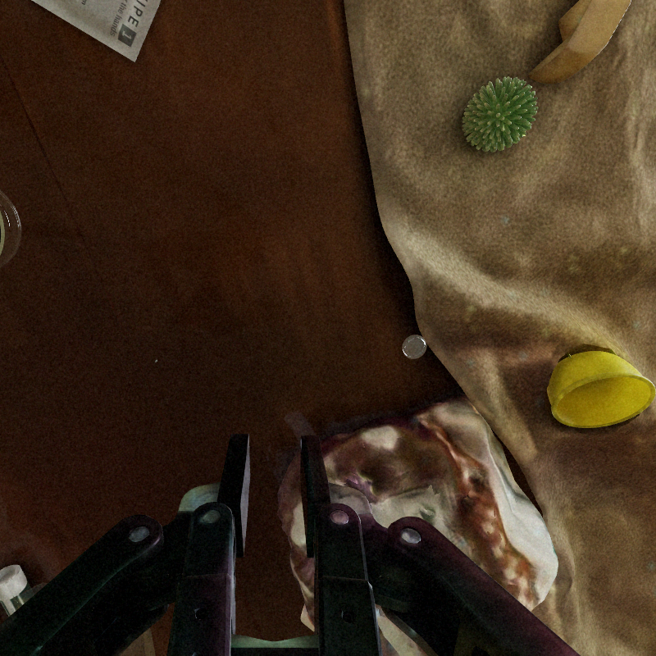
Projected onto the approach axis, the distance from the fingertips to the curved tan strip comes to 5.6 inches.
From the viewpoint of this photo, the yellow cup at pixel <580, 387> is 12.1 inches away.
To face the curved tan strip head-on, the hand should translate 7.3 inches to the right and 7.5 inches up.
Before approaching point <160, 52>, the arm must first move 2.6 inches to the left and 6.9 inches up.
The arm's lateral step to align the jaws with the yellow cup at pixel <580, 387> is 9.3 inches to the right.
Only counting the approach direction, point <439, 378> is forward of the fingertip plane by 5.7 inches.
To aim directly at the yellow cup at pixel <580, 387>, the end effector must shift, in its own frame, down.
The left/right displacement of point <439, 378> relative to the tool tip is 5.0 inches to the right.
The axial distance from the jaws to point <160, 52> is 5.4 inches.
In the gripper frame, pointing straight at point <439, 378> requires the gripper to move down.
